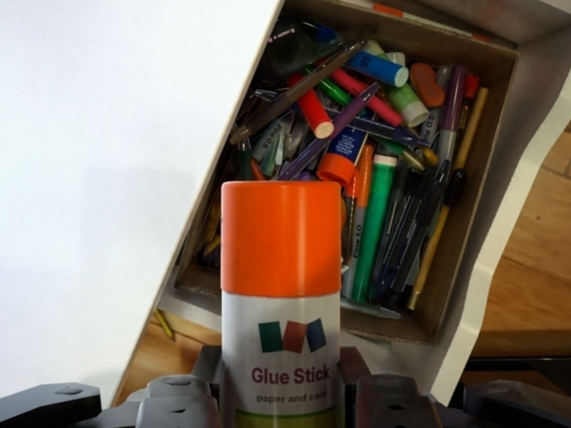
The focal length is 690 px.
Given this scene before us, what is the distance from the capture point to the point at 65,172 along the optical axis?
0.697ft

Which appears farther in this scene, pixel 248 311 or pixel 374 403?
pixel 248 311

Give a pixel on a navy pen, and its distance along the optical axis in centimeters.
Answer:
(401, 136), 53.4 centimeters

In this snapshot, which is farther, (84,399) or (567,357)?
(567,357)

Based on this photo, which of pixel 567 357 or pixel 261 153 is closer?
pixel 261 153

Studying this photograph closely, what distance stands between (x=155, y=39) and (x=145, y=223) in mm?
57

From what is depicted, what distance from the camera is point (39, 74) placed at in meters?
0.210

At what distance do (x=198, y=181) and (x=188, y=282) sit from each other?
1.051ft

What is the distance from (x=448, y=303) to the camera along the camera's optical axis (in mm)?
528

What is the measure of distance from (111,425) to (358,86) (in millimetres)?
453

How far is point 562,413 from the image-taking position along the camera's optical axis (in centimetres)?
11.0

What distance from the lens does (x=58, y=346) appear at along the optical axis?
217 mm

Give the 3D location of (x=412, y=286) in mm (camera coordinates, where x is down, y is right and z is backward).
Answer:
(61, 107, -583)

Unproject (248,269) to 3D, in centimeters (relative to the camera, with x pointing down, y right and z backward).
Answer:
(1.2, -0.8, -14.8)

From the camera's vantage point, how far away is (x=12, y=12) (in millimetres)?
208

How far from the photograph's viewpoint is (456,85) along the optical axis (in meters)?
0.539

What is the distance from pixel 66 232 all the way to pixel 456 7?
1.503 ft

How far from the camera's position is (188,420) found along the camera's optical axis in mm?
95
